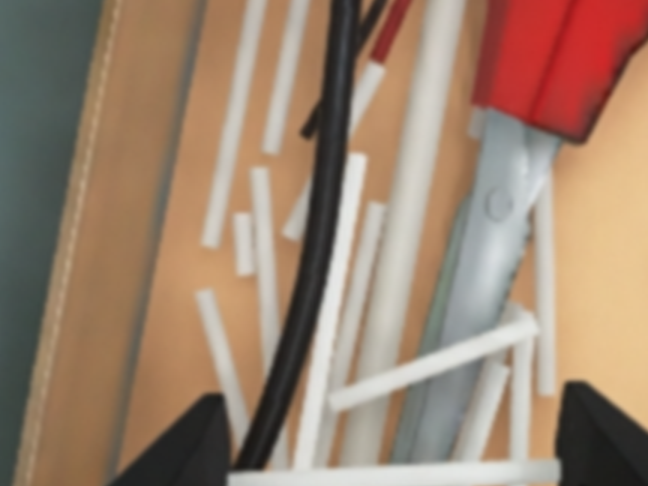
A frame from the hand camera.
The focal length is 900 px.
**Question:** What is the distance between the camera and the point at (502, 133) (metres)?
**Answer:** Around 0.158 metres.

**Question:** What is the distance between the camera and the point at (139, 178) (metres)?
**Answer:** Around 0.147 metres.

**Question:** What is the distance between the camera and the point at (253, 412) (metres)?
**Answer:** Around 0.173 metres.

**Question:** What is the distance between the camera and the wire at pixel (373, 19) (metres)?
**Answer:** Around 0.168 metres.

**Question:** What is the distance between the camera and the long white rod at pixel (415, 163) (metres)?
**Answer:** Around 0.164 metres.

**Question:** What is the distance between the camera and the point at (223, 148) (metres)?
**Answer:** Around 0.169 metres.

